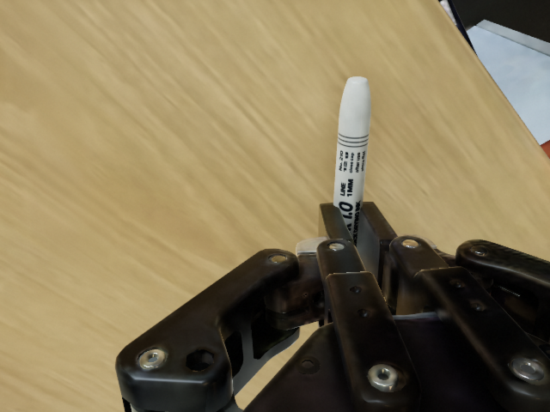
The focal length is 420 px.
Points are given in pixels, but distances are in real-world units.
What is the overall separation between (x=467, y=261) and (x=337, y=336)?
5.3 centimetres

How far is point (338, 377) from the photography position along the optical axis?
0.082 meters

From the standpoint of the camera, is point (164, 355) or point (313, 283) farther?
point (313, 283)

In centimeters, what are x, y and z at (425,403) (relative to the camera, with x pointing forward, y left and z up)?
(7.5, -2.7, -3.5)

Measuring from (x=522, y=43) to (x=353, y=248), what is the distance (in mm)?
764

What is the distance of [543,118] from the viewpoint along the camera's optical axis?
21.43 inches

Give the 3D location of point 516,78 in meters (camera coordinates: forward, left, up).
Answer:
(0.648, -0.372, 0.196)

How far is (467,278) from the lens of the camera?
0.101 m

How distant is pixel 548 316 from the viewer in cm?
10.8

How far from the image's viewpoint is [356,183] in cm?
15.5

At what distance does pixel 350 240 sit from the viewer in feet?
0.449

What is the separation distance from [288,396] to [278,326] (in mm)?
46

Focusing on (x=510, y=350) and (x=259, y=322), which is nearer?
(x=510, y=350)

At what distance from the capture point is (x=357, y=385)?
73mm

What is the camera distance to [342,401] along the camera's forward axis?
3.02 inches

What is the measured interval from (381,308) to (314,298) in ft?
0.124

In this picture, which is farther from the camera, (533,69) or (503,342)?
(533,69)
